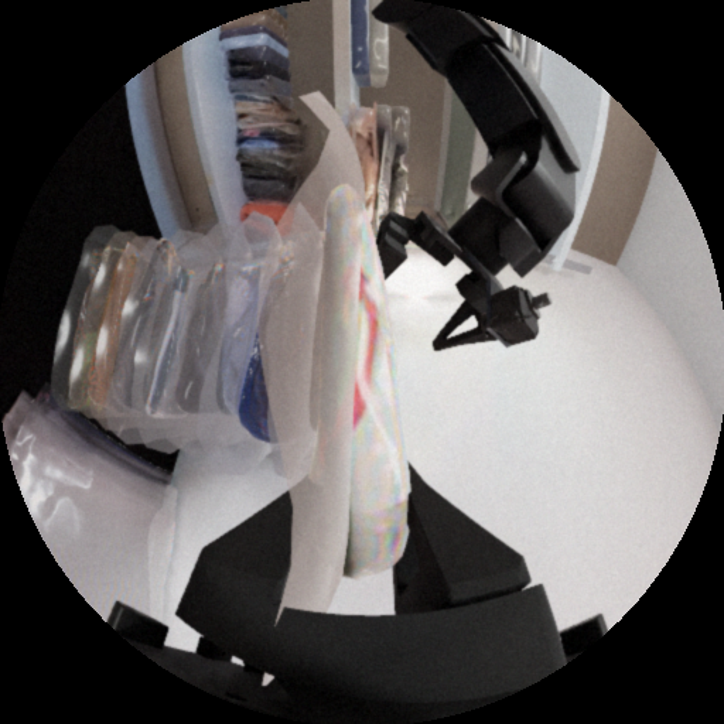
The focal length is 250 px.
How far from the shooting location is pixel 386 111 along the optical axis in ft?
1.26

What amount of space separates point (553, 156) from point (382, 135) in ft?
1.70

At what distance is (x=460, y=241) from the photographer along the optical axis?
0.17 metres

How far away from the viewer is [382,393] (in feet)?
0.24

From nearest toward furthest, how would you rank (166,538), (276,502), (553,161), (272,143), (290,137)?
1. (276,502)
2. (553,161)
3. (166,538)
4. (272,143)
5. (290,137)

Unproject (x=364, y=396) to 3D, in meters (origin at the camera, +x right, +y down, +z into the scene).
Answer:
(0.001, 0.010, 0.070)

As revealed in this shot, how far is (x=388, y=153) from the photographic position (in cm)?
47.8

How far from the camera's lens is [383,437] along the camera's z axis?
0.07 metres

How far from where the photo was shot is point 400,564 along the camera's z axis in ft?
0.23

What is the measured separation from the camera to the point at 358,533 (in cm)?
6.5

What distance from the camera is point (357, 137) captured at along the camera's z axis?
1.434 ft

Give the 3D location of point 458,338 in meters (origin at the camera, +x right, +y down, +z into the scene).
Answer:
(0.098, -0.024, 0.241)

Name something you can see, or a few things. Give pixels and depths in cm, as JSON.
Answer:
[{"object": "bagged patterned garment", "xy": [310, 376], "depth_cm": 4.4}]

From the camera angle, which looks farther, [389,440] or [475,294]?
[475,294]

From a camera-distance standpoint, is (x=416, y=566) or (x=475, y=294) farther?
(x=475, y=294)

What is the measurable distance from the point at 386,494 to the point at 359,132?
68.9 centimetres

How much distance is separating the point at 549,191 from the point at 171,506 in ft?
1.97

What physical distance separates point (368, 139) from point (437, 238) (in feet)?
1.76
